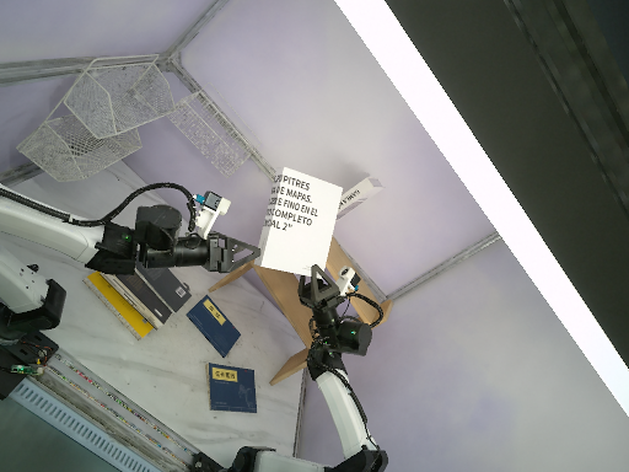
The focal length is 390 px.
Q: From where the camera stands, is the white book @ (297, 243) or point (89, 283) closer?
A: white book @ (297, 243)
Q: From where the camera stands, is the blue book @ (226, 385) or the white mesh basket @ (89, 110) closer?
A: white mesh basket
Q: From where the camera stands, is point (435, 229) or the yellow book @ (132, 322) closer?
A: yellow book @ (132, 322)
Q: From where the camera stands, is point (141, 361) or point (335, 454) closer?
A: point (141, 361)
Q: From where the camera stands, is point (15, 159) or point (290, 151) closer?
A: point (15, 159)
Q: How far away does the black book @ (132, 288) sit from the point where this was shot? (Unit: centimetres)
A: 104.7
Q: Less than 40 cm between the lens and point (397, 10)? (Y/N)
A: Y
